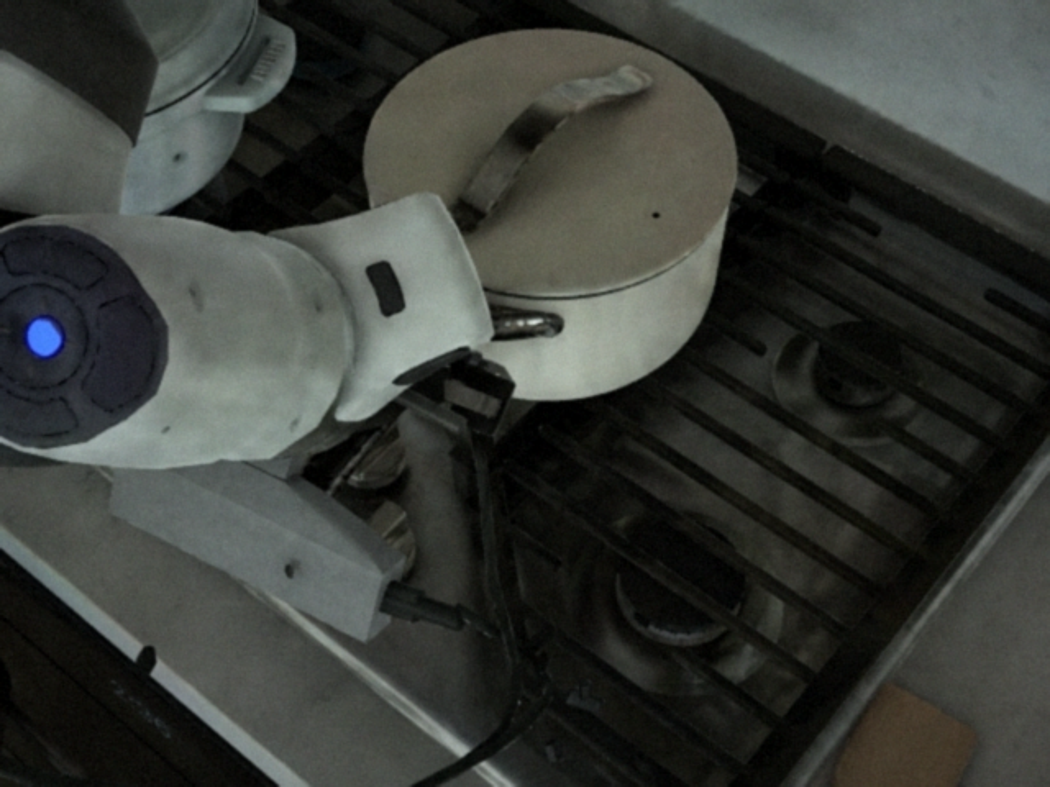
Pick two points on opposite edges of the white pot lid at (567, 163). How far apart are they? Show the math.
Actual size ≈ 20.0 cm
Opposite edges: (364, 163), (736, 163)
Size in pixels = 736 - 364 = 372 px
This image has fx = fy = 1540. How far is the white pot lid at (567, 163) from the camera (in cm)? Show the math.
Depth = focal length × actual size / size in pixels = 1540 × 20.0 / 372 = 82.8 cm
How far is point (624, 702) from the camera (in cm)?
89.2
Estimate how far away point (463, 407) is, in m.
0.70
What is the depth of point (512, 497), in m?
0.92
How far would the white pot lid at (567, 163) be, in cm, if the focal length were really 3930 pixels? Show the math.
Depth = focal length × actual size / size in pixels = 3930 × 20.0 / 372 = 211.3 cm
